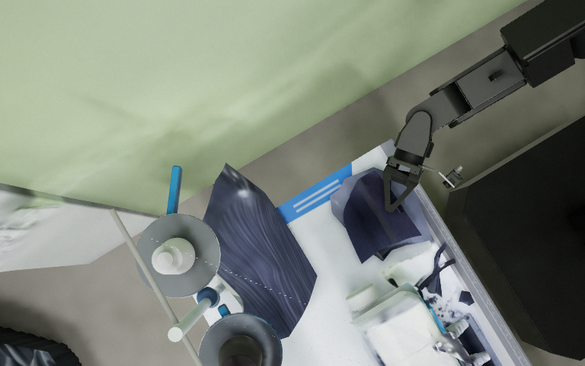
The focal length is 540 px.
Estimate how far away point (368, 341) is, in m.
0.882
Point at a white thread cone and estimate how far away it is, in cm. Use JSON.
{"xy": [174, 263], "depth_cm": 72.6}
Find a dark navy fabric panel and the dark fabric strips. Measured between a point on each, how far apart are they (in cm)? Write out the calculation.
Dark navy fabric panel: pixel (369, 237), depth ≈ 111.9 cm
Dark fabric strips: pixel (434, 286), depth ≈ 111.9 cm
Difference in the image plane ≈ 16.8 cm
Depth difference = 111.9 − 111.9 = 0.0 cm
Straight-line distance = √(difference in the image plane² + depth difference²) = √(16.8² + 0.0²) = 16.8 cm
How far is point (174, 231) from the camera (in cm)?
84.3
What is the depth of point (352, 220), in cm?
112.5
